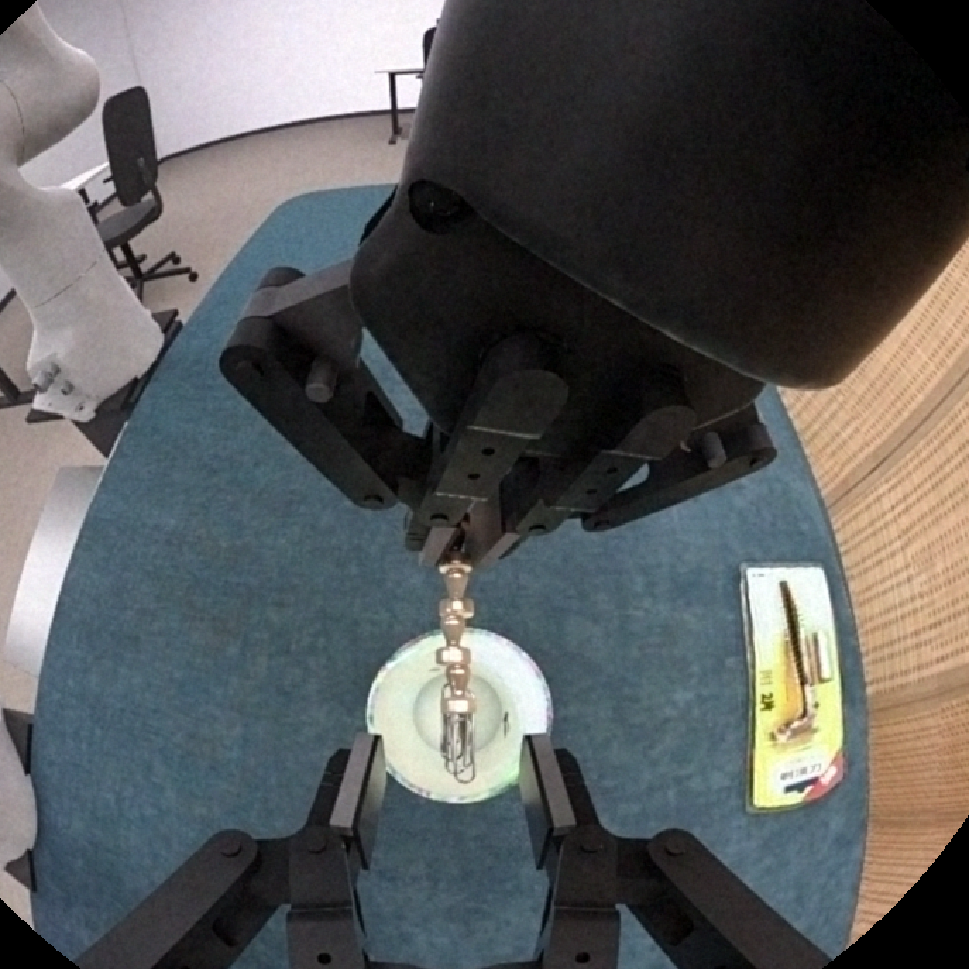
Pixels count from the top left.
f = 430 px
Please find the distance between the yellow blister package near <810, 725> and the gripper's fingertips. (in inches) Roughly 11 inches.
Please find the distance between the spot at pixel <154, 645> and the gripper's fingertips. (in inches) Roughly 10 inches.
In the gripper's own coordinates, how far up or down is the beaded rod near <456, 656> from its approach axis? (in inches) 1 inch up.
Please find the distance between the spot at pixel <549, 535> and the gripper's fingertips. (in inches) Roughly 8 inches.
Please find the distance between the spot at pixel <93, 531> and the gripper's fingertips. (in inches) Roughly 15 inches.
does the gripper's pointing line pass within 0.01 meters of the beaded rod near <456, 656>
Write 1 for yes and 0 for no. 0
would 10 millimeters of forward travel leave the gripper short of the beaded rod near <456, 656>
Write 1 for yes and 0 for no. 1
